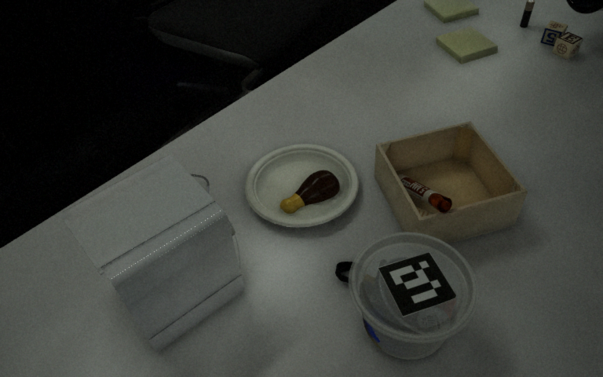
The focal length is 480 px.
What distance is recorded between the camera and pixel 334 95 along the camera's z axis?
0.793m

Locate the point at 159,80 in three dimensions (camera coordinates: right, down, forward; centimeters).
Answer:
(-63.5, -48.3, 216.8)

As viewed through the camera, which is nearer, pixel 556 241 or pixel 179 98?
pixel 556 241

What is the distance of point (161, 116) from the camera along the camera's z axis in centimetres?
204.8

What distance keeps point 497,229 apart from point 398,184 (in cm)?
13.6

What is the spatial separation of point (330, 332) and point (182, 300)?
158 millimetres

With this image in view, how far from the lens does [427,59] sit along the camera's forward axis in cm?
84.6

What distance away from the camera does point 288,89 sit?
0.814 m

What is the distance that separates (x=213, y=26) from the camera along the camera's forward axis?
1421 millimetres

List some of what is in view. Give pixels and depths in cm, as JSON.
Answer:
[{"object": "clear round lid", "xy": [427, 300], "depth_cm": 44.9}, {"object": "white plate", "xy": [269, 172], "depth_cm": 67.8}, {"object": "white box", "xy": [179, 281], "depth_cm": 46.6}, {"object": "wooden block", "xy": [565, 45], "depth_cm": 80.6}]

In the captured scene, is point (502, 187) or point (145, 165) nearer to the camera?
point (502, 187)

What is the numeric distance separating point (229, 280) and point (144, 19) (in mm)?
1221

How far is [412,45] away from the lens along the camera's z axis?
0.880 meters

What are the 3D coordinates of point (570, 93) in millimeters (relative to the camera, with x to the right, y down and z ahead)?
(421, -149, 758)

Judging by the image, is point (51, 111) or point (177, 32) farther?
point (51, 111)

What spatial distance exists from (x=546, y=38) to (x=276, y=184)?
1.833ft

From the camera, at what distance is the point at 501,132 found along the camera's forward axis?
2.320 ft

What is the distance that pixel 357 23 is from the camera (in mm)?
2466
